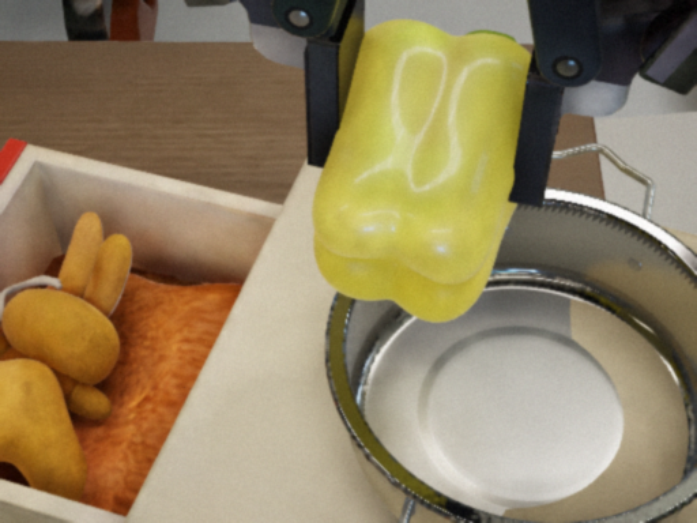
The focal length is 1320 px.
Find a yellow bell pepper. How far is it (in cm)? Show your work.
Pixel: (456, 115)
Edge pixels: (384, 299), (467, 32)
Size in the image = √((467 - 384)² + (299 - 32)²) = 280 px
True size ≈ 5.8 cm
Depth = focal length × true size / size in the image = 1320 × 5.8 / 280 = 27.3 cm
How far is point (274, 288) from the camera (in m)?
0.36
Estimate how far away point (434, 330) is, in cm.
34.6
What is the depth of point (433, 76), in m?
0.27
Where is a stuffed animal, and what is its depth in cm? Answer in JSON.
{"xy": [59, 373], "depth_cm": 37.2}
